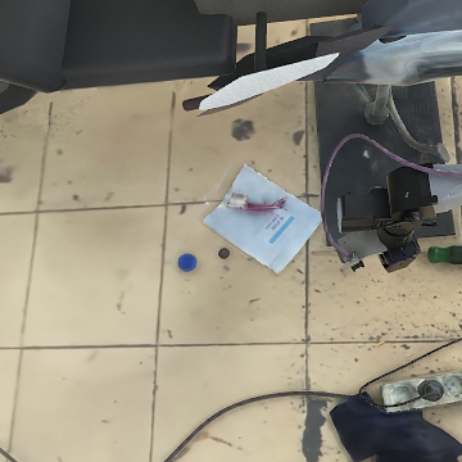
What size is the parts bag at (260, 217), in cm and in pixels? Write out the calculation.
Actual size ≈ 19.3 cm
Edges: (226, 194), (302, 245)
Size in the image = sqrt((302 - 226)^2 + (245 - 194)^2) = 92 px
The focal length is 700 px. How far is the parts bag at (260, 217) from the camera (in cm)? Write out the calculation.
Depth = focal length * actual size / size in the image = 700 * 19.3 / 92 = 146.8 cm
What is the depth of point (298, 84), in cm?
149.3
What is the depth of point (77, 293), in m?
1.451
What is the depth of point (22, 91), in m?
1.493
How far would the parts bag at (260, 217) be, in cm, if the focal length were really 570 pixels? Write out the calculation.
Depth = focal length * actual size / size in the image = 570 * 19.3 / 92 = 119.6 cm
